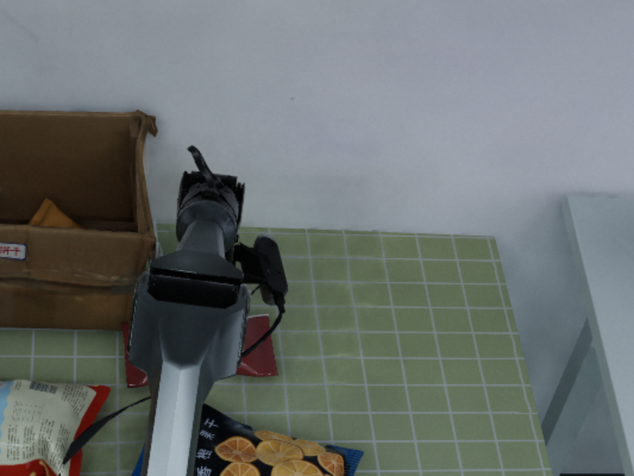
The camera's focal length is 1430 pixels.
Relative to the camera, pixel [92, 449] is deeper than pixel [144, 330] by 38 cm.
Ranking pixel [64, 338] and pixel [528, 317] by depth, the farther comes out as pixel [528, 317].
Pixel [144, 330] and pixel [513, 323] sit about 70 cm from each other.
The distance between the lens and pixel [628, 465] is 152 cm.
The distance from pixel [528, 317] to pixel [92, 449] is 71 cm.
